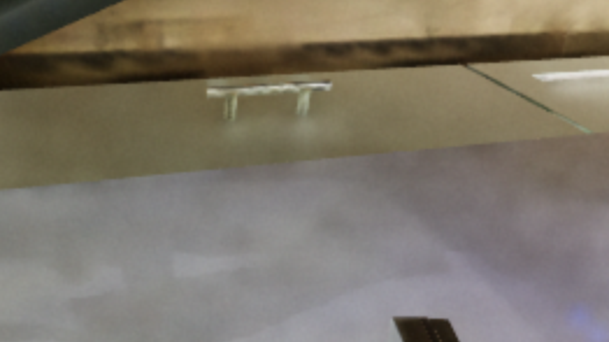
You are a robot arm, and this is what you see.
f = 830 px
Prompt: How far is the spot at 366,150 from me, looking through this camera in m? A rough figure will do.
Response: ~0.76 metres

Prompt: What's the camera's distance to the spot at 82,168 in m? A rough figure will do.
Response: ~0.69 metres

Prompt: Give me the range from the camera to the spot at 349,222. Answer in m. A rough figure will do.
Response: ~0.29 metres

Prompt: Could you estimate how far the spot at 228,212 is from the camera in m? A rough figure will do.
Response: ~0.29 metres

Prompt: please estimate depth for the spot at 235,210
Answer in m. A rough figure will do.
Response: ~0.29 metres

Prompt: What's farther from the viewpoint: the spot at 361,133 or the spot at 135,319?
Response: the spot at 361,133

Prompt: Quick check: how far is the spot at 366,150 from the spot at 135,319 in m? A rough figure will do.
Response: ~0.55 metres

